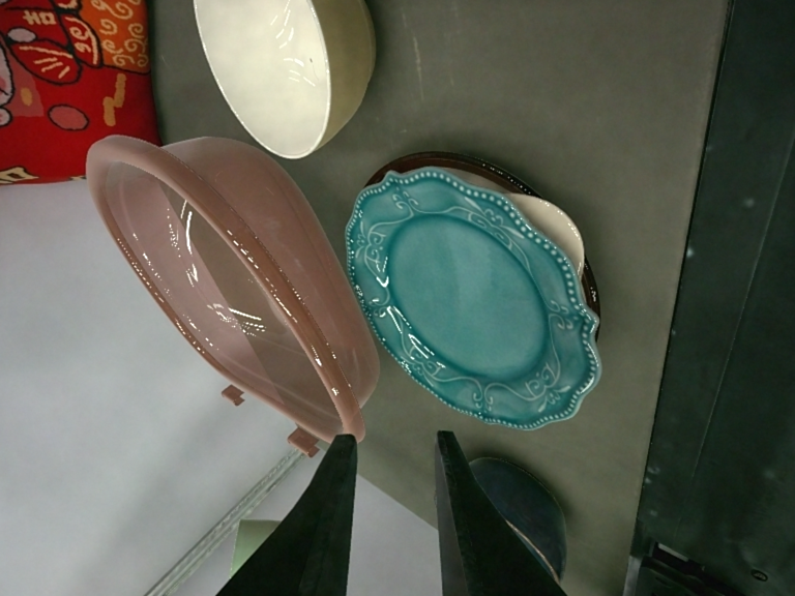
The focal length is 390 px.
**Question:** Compute the displacement from the fingertips to point 710,26 in the end-effector frame.
**Answer:** 125 mm to the right; 153 mm up; 64 mm forward.

**Question:** Estimate how far the translucent pinkish plastic basin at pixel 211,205 sits to the left or right of the gripper tips.
**Answer:** 124 mm to the left.

**Question:** In the end effector's frame, what's the up/down move from the current aim to the translucent pinkish plastic basin?
**Answer:** 83 mm up.

**Question:** I want to know how far the teal scalloped plate at pixel 533,344 is from the camera.
**Answer:** Roughly 258 mm.

**Question:** What advance is still needed to bring the fingertips level with the translucent pinkish plastic basin?
**Answer:** Roughly 159 mm.

**Question:** Across and up/down, how far is point 353,151 from where the TCP is pointing?
**Answer:** 35 mm to the left; 124 mm up.

**Question:** how much do we shift the wrist sideways to center the fingers on the teal scalloped plate at pixel 533,344
**Answer:** 91 mm to the right.

